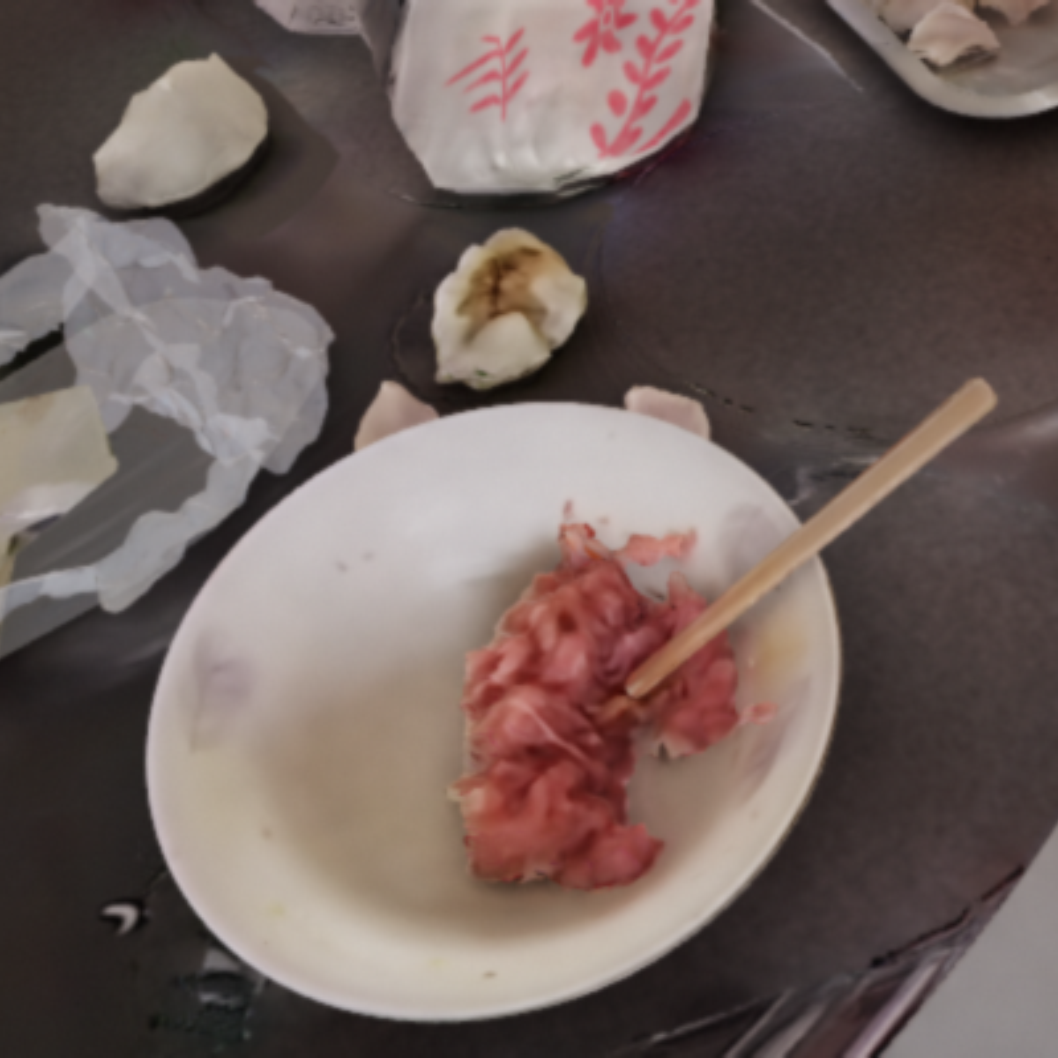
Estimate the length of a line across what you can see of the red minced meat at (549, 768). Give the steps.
Actual span ≈ 9.8 cm
Edge pixels: (468, 873), (692, 587)
Span in the image = √((692 − 468)² + (873 − 587)²) = 363 px
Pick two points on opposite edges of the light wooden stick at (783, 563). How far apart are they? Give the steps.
Actual span ≈ 12.4 cm
Edge pixels: (629, 695), (989, 387)
Span in the image = √((989 − 629)² + (695 − 387)²) = 474 px
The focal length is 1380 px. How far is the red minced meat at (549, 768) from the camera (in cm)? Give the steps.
Depth = focal length × actual span ÷ span in the image = 1380 × 9.8 ÷ 363 = 37.3 cm
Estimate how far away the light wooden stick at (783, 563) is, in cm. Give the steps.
Depth = focal length × actual span ÷ span in the image = 1380 × 12.4 ÷ 474 = 36.1 cm
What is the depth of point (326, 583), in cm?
39.5
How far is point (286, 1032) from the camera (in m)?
0.357
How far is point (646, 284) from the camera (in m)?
0.511
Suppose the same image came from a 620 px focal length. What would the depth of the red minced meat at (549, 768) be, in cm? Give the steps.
Depth = focal length × actual span ÷ span in the image = 620 × 9.8 ÷ 363 = 16.7 cm
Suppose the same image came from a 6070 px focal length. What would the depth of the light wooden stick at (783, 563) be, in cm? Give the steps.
Depth = focal length × actual span ÷ span in the image = 6070 × 12.4 ÷ 474 = 158.8 cm
